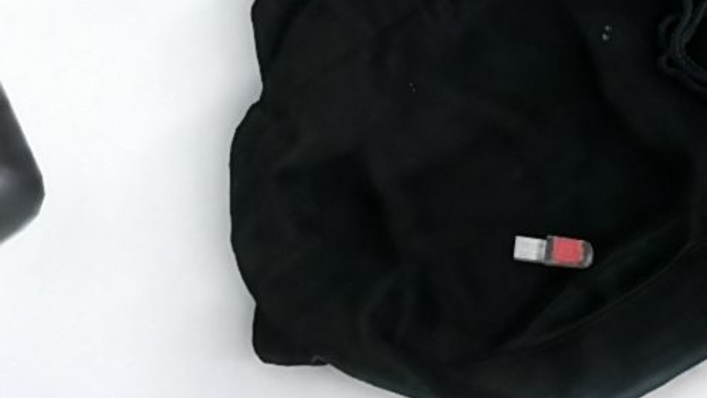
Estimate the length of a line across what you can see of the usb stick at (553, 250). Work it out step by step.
Physical size ≈ 4.1 cm
Edge pixels: (515, 247), (593, 254)
Size in the image = √((593 - 515)² + (254 - 247)²) = 78 px
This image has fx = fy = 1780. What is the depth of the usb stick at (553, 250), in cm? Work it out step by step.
Depth = focal length · physical size / size in the image = 1780 · 4.1 / 78 = 93.6 cm
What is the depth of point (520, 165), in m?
0.947
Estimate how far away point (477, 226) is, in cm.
93.8
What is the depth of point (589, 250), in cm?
91.9
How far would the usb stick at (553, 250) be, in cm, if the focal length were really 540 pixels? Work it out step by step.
Depth = focal length · physical size / size in the image = 540 · 4.1 / 78 = 28.4 cm
